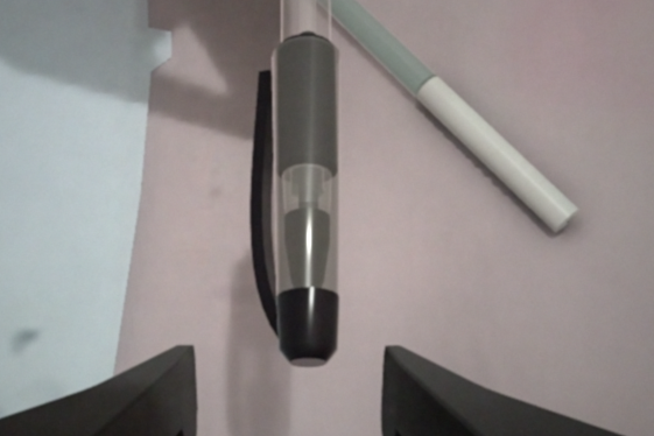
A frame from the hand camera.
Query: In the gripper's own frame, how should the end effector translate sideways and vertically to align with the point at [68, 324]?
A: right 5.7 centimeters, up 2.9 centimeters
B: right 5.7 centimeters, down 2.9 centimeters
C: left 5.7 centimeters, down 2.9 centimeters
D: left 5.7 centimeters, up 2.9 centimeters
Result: C
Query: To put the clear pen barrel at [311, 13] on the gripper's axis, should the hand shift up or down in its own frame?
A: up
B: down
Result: A
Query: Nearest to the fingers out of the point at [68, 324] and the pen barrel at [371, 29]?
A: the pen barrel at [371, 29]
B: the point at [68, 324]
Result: B
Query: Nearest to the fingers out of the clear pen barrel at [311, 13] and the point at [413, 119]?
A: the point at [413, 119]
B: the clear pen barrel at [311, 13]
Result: B
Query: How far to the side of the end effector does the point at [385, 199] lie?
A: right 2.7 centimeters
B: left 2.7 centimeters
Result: A
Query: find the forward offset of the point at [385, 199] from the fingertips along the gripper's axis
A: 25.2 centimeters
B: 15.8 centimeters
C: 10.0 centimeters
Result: C
